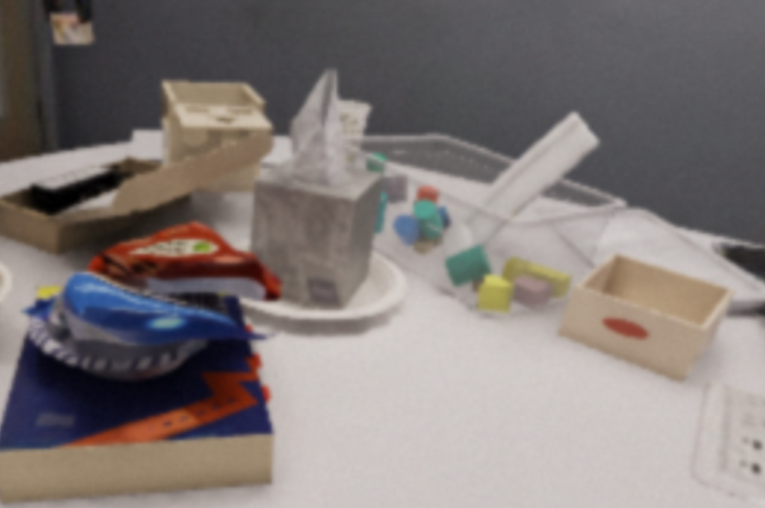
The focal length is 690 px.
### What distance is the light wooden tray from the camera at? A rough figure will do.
68cm

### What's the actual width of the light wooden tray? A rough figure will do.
16cm

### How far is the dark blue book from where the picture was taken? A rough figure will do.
46cm

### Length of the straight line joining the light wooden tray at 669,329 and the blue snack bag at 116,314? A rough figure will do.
54cm

